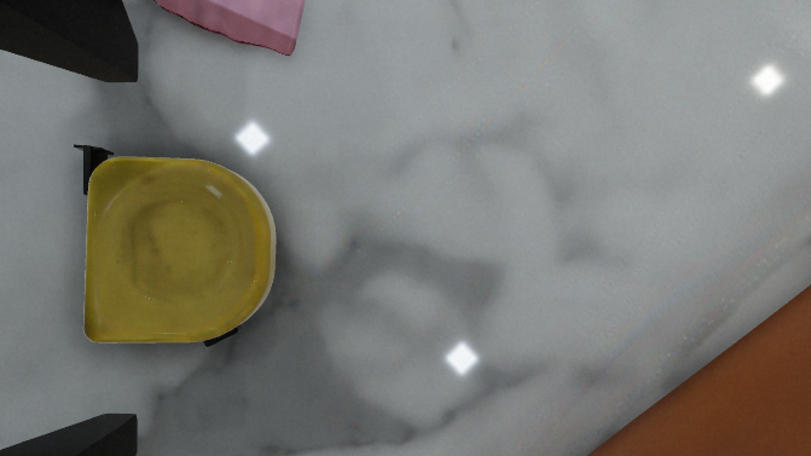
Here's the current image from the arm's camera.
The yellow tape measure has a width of 5 cm.
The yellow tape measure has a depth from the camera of 20 cm.
